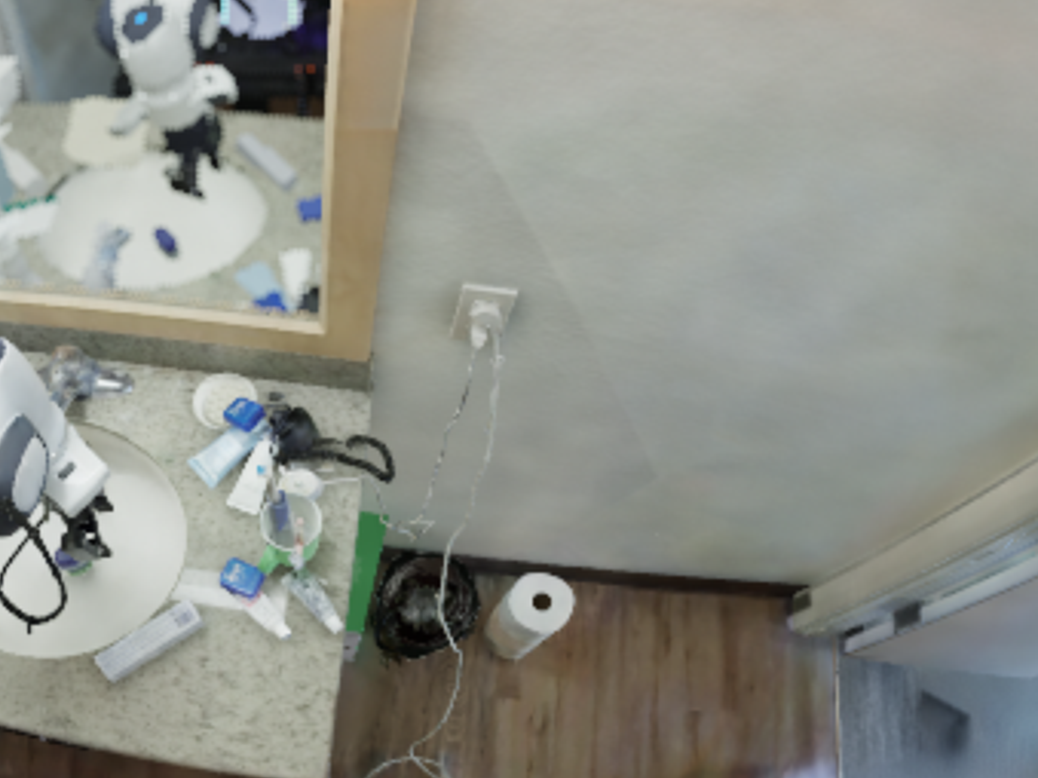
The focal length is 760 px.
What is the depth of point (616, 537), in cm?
162.5
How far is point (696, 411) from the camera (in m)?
1.108
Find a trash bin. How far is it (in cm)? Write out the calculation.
Pixel: (396, 638)
Edges: (370, 617), (477, 590)
Size in pixels = √((477 - 370)² + (617 - 590)²) = 110 px
Physical size ≈ 24.3 cm
Depth = focal length × physical size / size in pixels = 760 × 24.3 / 110 = 167.9 cm
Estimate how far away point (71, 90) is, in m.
0.636
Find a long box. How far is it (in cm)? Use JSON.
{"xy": [169, 623], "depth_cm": 89.2}
